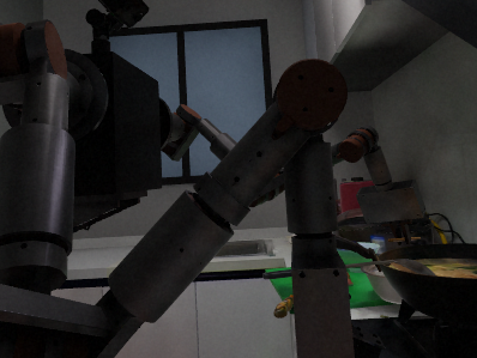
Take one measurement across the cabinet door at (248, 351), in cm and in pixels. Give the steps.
Actual span ≈ 40.3 cm
Opposite edges: (199, 354), (294, 350)
Apparent span = √((294 - 199)² + (354 - 350)²) = 95 px
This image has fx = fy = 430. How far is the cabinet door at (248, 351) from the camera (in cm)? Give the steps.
Distance from the camera = focal length × actual span / apparent span = 430 × 40.3 / 95 = 182.4 cm
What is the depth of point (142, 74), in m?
0.998
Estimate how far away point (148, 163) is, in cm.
99.4
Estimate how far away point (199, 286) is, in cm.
184.6
